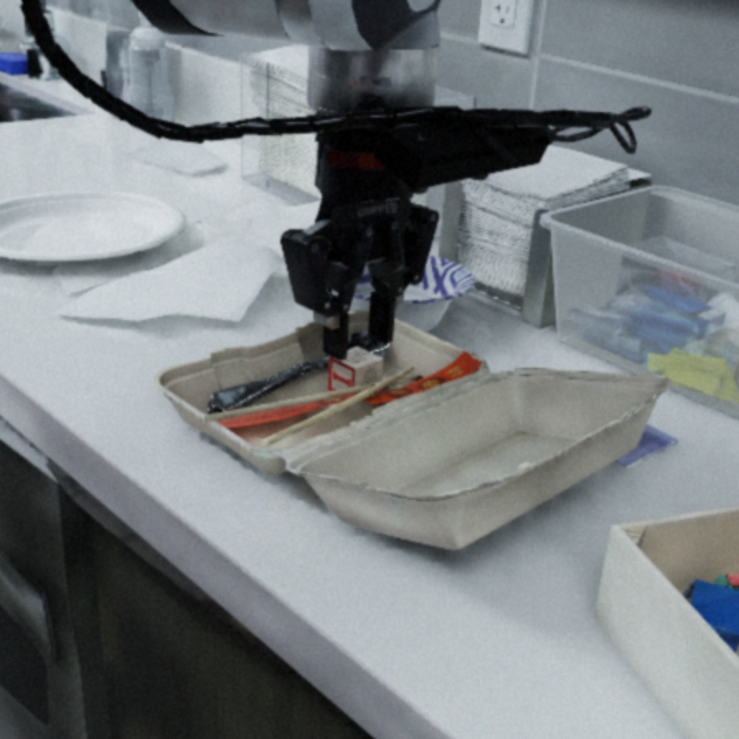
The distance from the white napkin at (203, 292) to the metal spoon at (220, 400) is 8.5 inches.
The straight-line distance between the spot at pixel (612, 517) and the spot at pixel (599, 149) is 20.4 inches.
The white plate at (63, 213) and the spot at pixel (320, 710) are 28.6 inches apart.
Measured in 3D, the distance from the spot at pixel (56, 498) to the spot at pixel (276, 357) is 7.8 inches.
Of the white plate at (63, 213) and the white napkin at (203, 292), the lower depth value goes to the white napkin.
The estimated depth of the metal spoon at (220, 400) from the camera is 29.6 inches.
